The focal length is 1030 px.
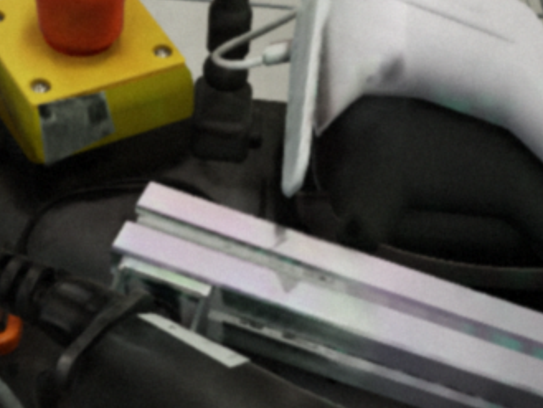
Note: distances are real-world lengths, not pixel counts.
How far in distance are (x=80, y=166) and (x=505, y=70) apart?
0.646 ft

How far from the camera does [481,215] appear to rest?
1.477ft

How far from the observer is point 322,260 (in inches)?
16.64

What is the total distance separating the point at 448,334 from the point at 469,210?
0.224 feet

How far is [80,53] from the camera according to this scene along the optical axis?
472 millimetres

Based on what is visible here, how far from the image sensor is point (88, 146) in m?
0.48

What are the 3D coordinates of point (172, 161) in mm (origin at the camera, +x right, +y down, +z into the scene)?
(-47, -21, 518)

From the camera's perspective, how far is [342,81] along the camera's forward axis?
0.44 metres

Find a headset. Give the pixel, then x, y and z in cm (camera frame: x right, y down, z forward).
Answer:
(378, 50), at (4.6, -6.5, 43.4)

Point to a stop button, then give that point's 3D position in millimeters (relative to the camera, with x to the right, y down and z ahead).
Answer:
(113, 88), at (-67, -50, 467)

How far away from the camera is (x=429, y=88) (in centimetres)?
44.6

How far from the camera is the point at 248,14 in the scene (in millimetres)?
499

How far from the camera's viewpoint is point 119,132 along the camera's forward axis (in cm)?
48.2

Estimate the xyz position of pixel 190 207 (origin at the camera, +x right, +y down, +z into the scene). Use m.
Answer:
(-0.032, 0.002, 0.434)
